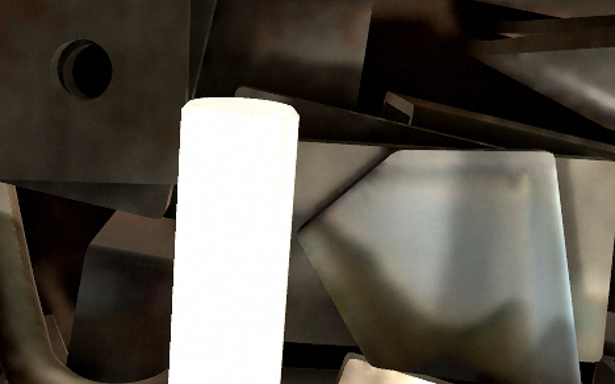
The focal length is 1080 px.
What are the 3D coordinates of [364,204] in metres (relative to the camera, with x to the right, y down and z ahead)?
(0.008, 0.002, 0.156)

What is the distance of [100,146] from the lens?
153mm

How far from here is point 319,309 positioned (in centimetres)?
16.2

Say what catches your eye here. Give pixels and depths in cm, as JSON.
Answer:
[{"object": "grey scrap offcut", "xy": [447, 263], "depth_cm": 15.8}]

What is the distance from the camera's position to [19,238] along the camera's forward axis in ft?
0.613

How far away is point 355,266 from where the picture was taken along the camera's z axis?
157 mm

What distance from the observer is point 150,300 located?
17.2 cm

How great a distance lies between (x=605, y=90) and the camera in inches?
5.90

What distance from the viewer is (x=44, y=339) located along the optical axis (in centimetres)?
17.3

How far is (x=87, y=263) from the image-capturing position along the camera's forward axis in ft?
0.560

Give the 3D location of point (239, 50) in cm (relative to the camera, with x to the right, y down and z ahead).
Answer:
(-1.0, -2.2, 16.6)
